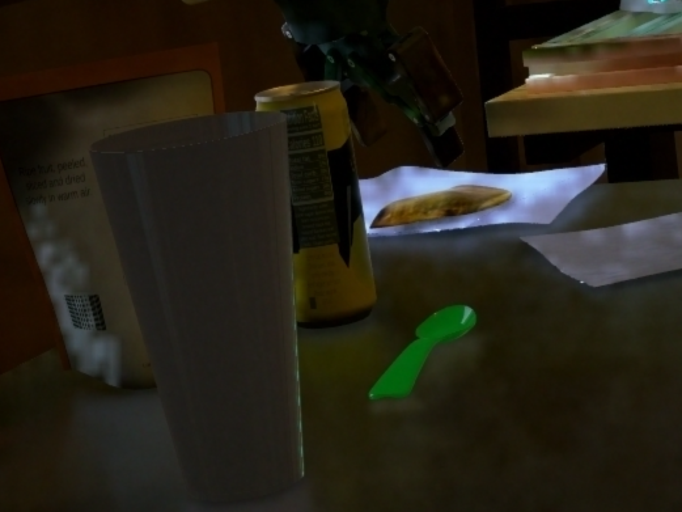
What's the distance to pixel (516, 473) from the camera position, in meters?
Around 1.12 m.
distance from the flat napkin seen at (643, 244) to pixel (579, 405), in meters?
Around 0.35 m.
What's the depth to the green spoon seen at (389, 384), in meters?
Around 1.30 m.
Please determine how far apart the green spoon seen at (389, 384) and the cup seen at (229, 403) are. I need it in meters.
Around 0.19 m.
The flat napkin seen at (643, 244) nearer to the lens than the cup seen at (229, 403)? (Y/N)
N.
